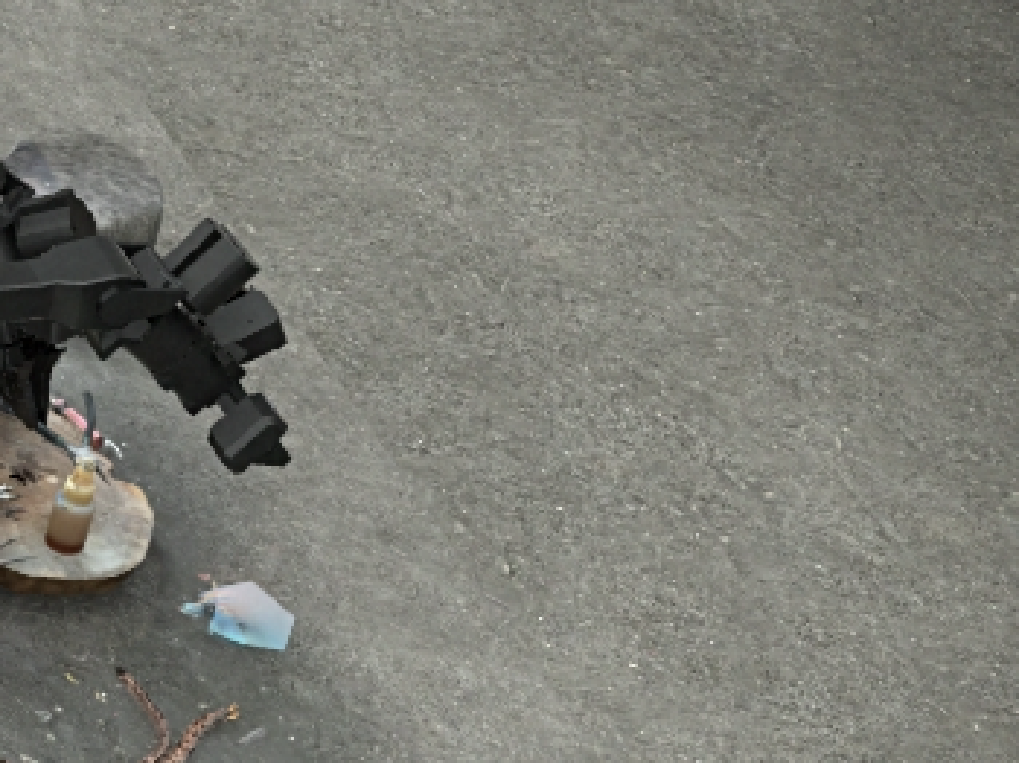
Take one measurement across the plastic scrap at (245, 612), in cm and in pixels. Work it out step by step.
Actual span ≈ 9.4 cm
Opposite edges: (204, 592), (289, 634)
Span in pixels = √((289 − 204)² + (634 − 592)²) = 95 px
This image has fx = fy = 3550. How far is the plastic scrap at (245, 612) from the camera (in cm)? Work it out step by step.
Distance = focal length × actual span ÷ span in pixels = 3550 × 9.4 ÷ 95 = 351.3 cm
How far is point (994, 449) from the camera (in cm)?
428.0
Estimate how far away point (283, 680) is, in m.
3.454
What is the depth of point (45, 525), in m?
3.454
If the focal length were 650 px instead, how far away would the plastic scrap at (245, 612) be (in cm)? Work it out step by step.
Distance = focal length × actual span ÷ span in pixels = 650 × 9.4 ÷ 95 = 64.3 cm
